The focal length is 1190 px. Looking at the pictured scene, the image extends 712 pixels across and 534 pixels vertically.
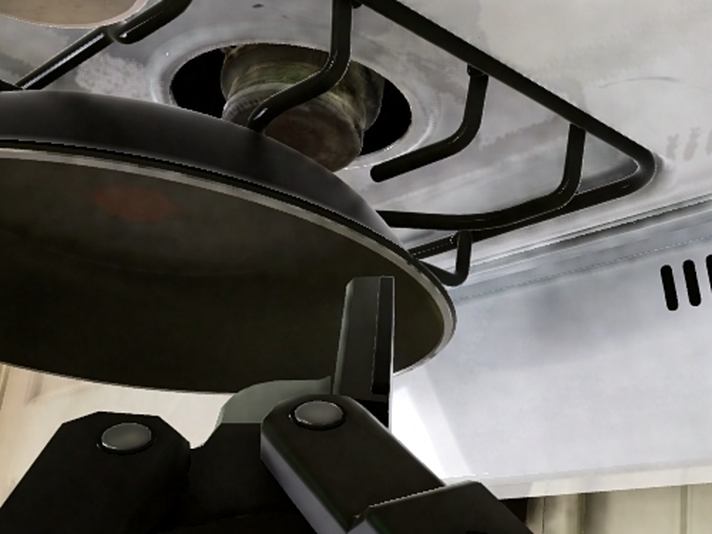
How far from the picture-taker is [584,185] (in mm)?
518

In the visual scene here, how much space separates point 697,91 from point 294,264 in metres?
0.19

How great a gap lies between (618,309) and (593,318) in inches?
0.57

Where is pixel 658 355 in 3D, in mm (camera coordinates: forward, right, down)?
(511, 130, 38)

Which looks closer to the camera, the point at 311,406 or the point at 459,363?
the point at 311,406

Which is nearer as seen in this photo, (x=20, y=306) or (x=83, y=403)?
(x=20, y=306)

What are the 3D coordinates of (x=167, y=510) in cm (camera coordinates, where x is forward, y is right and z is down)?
(11.2, -1.8, 2.3)

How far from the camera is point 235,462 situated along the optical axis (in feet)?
0.40

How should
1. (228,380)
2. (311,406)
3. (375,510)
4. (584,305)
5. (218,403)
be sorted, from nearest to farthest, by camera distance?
(375,510) < (311,406) < (584,305) < (228,380) < (218,403)

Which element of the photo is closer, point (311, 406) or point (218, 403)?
point (311, 406)

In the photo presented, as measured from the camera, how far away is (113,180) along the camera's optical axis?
0.46 metres

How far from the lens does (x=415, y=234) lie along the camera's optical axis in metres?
0.59

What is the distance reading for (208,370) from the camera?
58.2cm

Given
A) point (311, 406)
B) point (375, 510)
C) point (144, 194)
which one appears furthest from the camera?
point (144, 194)

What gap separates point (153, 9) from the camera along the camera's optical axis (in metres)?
0.35

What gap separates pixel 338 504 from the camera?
0.11 meters

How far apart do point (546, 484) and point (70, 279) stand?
247 mm

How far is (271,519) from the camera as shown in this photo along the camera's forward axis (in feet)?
0.38

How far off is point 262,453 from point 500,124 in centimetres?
40.0

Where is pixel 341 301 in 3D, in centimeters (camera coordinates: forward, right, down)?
(53.1, -0.7, 1.5)

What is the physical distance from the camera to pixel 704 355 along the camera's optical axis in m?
0.49

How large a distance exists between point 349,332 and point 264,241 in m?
0.36

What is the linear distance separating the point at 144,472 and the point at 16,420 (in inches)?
59.64
